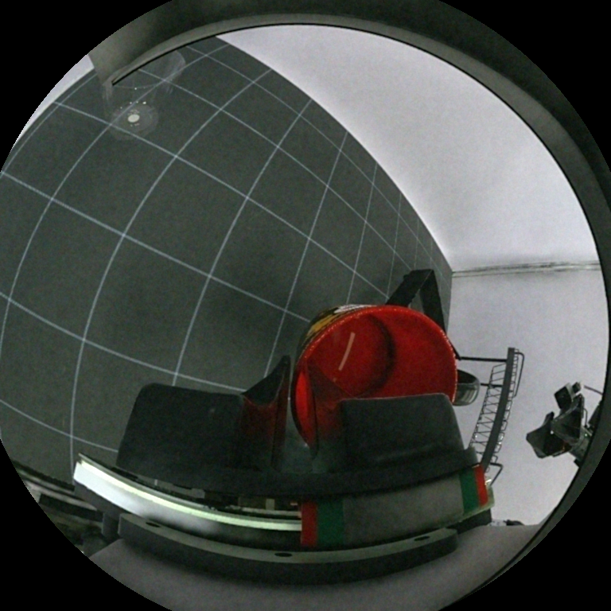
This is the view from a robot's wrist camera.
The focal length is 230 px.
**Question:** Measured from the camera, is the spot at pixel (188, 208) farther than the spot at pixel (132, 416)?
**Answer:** Yep

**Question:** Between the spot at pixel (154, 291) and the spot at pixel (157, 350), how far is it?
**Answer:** 58 mm

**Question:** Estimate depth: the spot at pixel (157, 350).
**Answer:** 191 mm

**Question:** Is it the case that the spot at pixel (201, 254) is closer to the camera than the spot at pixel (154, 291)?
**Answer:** Nope

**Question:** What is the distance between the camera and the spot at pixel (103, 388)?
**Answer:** 151 mm

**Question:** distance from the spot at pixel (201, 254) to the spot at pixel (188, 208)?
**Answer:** 54 mm

